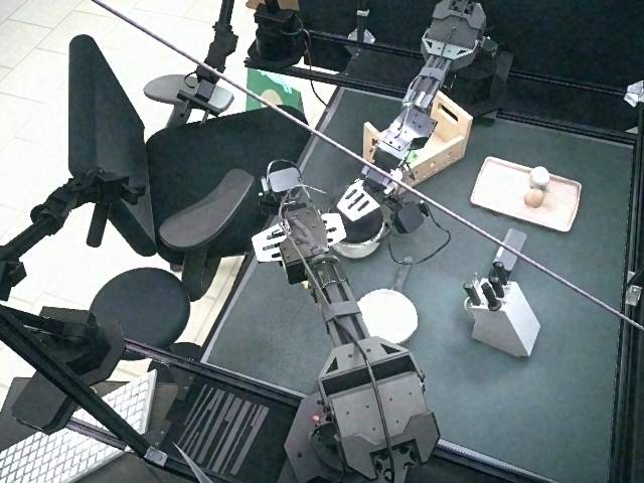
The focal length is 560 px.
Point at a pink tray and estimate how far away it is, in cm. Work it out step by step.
Position in the image: (559, 200)
Opposite edges: (477, 179), (576, 209)
Size in pixels = sqrt((576 - 477)^2 + (209 - 179)^2) = 103 px
Real size ≈ 22.4 cm
Distance = focal length * real size / size in pixels = 560 * 22.4 / 103 = 121.8 cm
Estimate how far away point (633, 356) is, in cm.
104.9
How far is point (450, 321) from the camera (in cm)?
110.2
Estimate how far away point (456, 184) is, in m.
1.299
